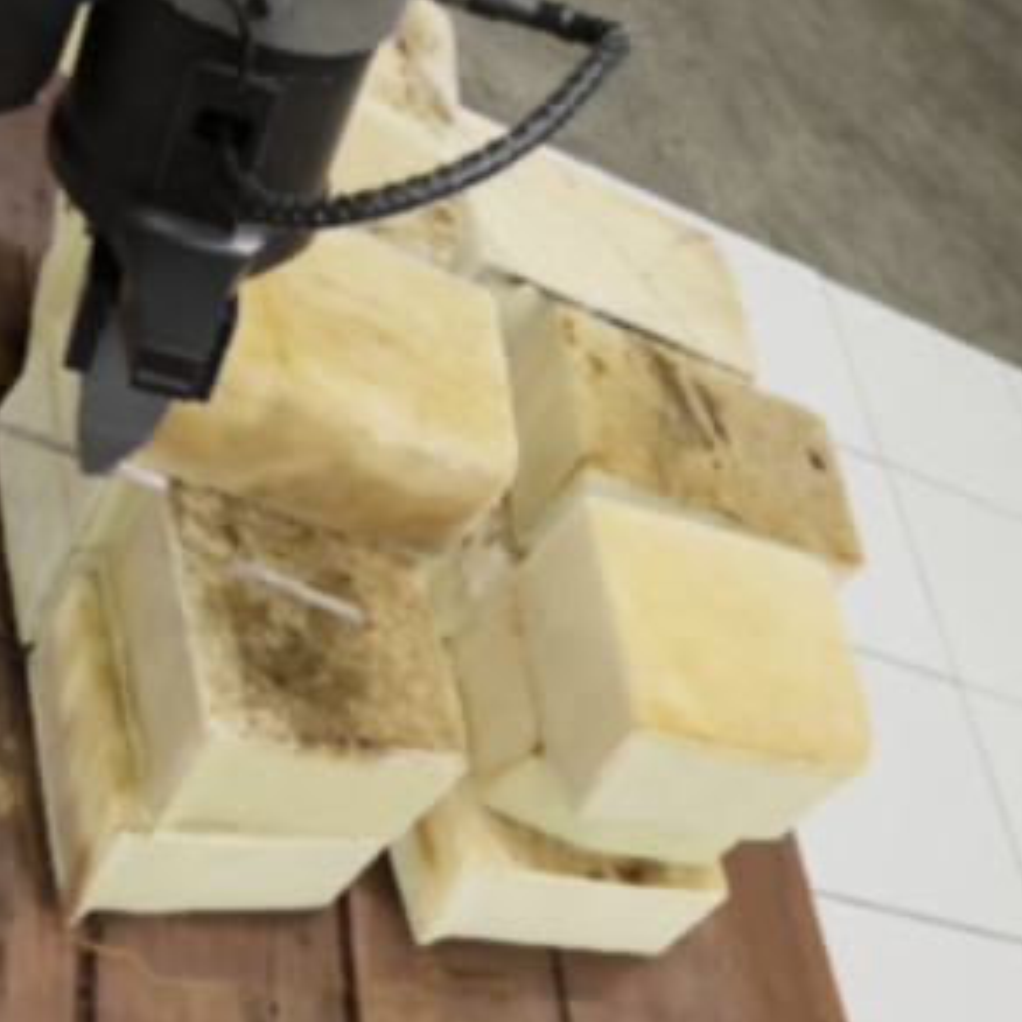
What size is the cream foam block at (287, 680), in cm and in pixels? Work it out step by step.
Actual span ≈ 11.3 cm
Endpoints: (255, 504), (315, 832)
Span in the image = √((315 − 255)² + (832 − 504)²) = 333 px
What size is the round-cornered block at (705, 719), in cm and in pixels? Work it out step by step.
Actual span ≈ 11.9 cm
Endpoints: (667, 514), (727, 836)
Span in the image = √((727 − 667)² + (836 − 514)²) = 328 px
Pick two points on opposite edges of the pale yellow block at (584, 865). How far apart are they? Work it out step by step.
Actual span ≈ 13.2 cm
Endpoints: (392, 856), (724, 872)
Span in the image = √((724 − 392)² + (872 − 856)²) = 332 px
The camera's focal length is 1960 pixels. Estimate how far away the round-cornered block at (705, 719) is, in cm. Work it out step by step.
Distance from the camera = focal length × actual span ÷ span in the image = 1960 × 11.9 ÷ 328 = 71.1 cm
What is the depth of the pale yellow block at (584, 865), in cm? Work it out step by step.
Distance from the camera = focal length × actual span ÷ span in the image = 1960 × 13.2 ÷ 332 = 77.9 cm
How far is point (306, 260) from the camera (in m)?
0.681
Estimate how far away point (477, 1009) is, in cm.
72.0
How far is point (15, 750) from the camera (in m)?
0.668
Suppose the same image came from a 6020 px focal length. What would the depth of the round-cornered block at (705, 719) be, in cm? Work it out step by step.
Distance from the camera = focal length × actual span ÷ span in the image = 6020 × 11.9 ÷ 328 = 218.4 cm
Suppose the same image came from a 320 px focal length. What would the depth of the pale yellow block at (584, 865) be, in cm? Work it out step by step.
Distance from the camera = focal length × actual span ÷ span in the image = 320 × 13.2 ÷ 332 = 12.7 cm
